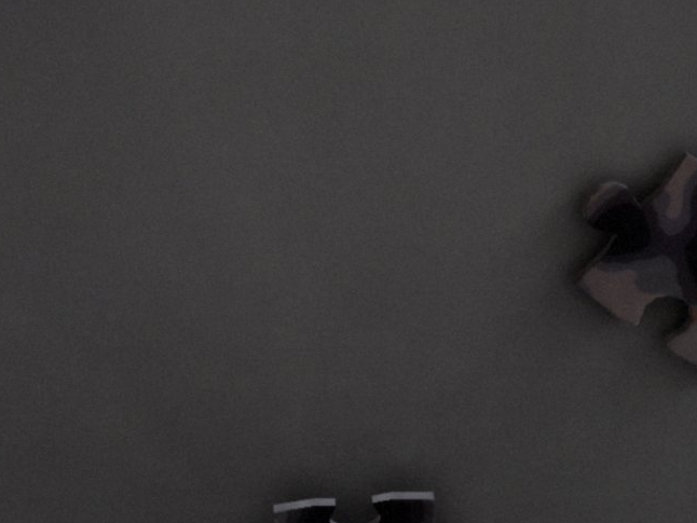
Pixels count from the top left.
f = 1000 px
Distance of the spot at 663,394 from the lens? Approximately 4.0 in.
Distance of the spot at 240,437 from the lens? Approximately 4.1 in.
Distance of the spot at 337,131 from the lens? Approximately 3.5 in.
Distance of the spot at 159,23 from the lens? Approximately 3.4 in.
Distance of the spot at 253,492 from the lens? Approximately 4.3 in.
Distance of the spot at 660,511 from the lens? Approximately 4.3 in.
